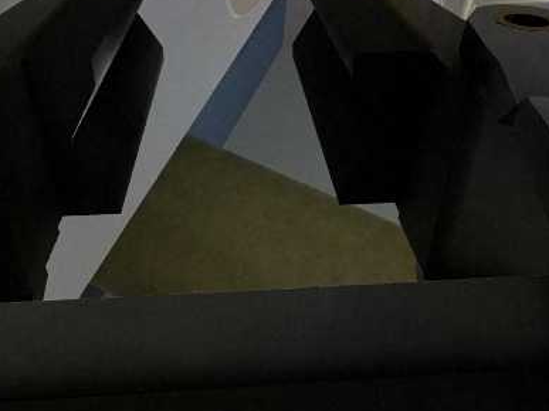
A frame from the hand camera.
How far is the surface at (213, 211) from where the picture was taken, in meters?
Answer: 0.369 meters.
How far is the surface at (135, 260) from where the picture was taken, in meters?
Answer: 0.375 meters.
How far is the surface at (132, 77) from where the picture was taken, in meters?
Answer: 0.082 meters.
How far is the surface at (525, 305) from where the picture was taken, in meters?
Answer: 0.026 meters.
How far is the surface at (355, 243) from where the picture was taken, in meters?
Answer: 0.369 meters.
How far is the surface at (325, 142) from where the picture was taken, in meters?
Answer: 0.074 meters.
